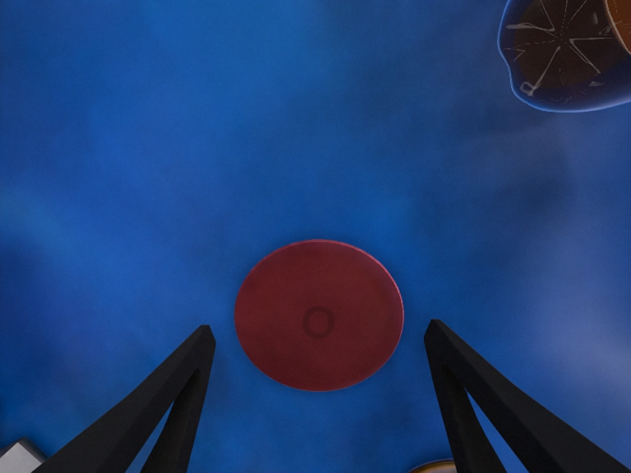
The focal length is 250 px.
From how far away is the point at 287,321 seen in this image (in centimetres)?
13.2

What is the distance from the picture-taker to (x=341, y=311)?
131 mm

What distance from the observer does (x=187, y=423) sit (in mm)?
86

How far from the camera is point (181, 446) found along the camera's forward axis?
0.082m

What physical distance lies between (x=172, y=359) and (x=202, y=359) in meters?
0.016

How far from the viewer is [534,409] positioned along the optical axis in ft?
0.200

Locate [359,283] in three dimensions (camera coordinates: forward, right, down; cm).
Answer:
(12.7, 2.2, 2.4)

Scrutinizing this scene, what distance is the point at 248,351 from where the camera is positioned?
13.7 cm

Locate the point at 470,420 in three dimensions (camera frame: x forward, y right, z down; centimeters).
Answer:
(8.4, 5.2, 6.2)

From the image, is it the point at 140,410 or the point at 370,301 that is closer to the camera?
the point at 140,410

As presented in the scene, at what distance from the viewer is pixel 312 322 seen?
13.2 cm

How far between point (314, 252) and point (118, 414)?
85mm

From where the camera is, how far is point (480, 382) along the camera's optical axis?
0.234ft

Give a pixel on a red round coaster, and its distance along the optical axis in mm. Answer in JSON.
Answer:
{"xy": [288, 301], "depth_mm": 129}

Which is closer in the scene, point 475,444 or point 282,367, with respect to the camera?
point 475,444

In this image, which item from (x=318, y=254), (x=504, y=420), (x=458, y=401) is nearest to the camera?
(x=504, y=420)
